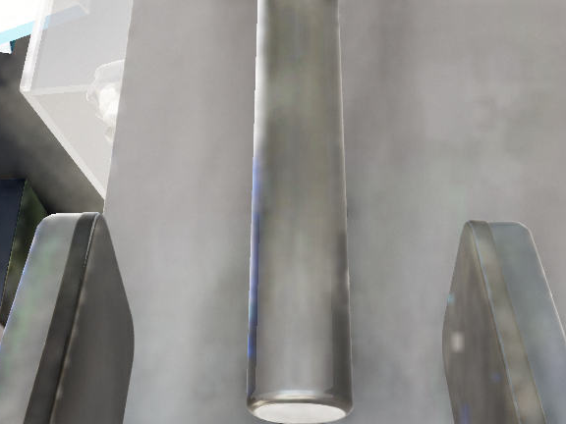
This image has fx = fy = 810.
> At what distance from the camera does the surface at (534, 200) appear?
In camera coordinates, the surface at (534, 200) has a depth of 12.9 cm.
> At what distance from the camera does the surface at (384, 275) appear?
In camera coordinates, the surface at (384, 275) has a depth of 12.6 cm.
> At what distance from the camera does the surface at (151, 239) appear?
In camera coordinates, the surface at (151, 239) has a depth of 13.5 cm.
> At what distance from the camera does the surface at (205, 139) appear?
In camera coordinates, the surface at (205, 139) has a depth of 14.4 cm.
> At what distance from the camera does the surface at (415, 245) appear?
In camera coordinates, the surface at (415, 245) has a depth of 12.8 cm.
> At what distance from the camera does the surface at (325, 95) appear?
In camera coordinates, the surface at (325, 95) has a depth of 10.3 cm.
